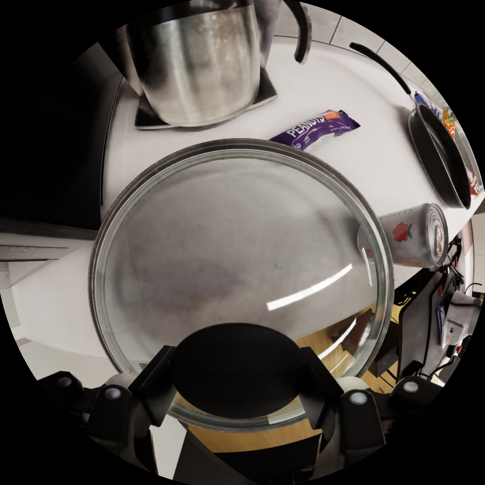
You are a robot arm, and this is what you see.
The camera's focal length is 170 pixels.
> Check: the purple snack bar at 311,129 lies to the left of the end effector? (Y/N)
N
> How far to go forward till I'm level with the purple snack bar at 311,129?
6.9 cm
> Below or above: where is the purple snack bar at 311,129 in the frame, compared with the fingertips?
above
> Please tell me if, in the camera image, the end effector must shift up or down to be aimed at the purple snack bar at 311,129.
up
